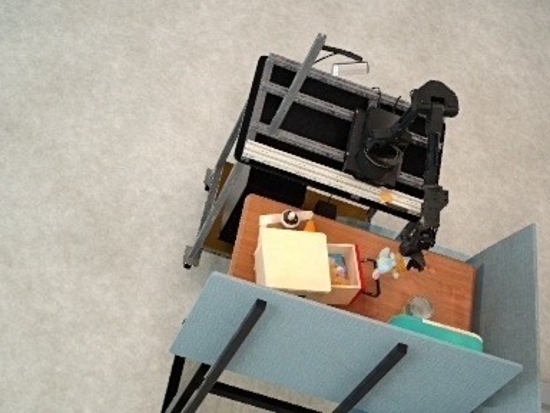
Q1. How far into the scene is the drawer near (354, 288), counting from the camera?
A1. Maybe 8.5 feet.

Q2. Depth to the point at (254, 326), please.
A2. Its depth is about 7.9 feet.

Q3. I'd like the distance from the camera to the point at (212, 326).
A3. Roughly 8.0 feet from the viewpoint.

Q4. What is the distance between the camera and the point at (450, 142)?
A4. Looks like 12.7 feet.

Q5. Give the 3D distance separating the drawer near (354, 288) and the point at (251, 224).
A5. I get 1.0 feet.

